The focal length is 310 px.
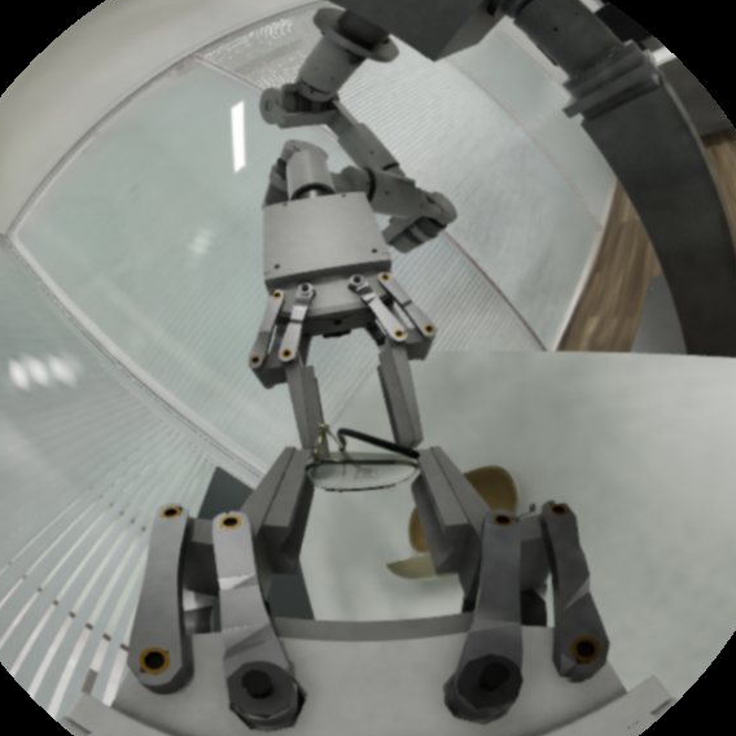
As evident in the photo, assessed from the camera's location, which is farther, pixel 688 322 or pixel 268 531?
pixel 688 322

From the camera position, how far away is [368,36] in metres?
0.304

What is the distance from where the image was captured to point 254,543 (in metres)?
0.070

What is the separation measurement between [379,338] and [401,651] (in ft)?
0.631

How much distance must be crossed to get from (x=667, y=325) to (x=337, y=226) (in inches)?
34.21

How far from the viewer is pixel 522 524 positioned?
7.6 centimetres

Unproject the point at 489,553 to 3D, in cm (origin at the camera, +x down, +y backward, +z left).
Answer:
(4.3, -6.1, -2.9)

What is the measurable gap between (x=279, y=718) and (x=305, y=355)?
199 millimetres

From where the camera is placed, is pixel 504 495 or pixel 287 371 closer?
pixel 287 371

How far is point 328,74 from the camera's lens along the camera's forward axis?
0.382 m

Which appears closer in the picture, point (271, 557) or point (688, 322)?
point (271, 557)

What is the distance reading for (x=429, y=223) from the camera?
1.732ft

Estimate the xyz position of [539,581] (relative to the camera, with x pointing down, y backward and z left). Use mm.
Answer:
(66, -72, -55)

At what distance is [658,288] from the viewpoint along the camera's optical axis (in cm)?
62.3

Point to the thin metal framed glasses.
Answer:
[340, 467]

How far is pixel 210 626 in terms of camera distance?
0.058 metres

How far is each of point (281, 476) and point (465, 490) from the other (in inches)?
2.59

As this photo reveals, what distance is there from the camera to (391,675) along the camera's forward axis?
34 millimetres
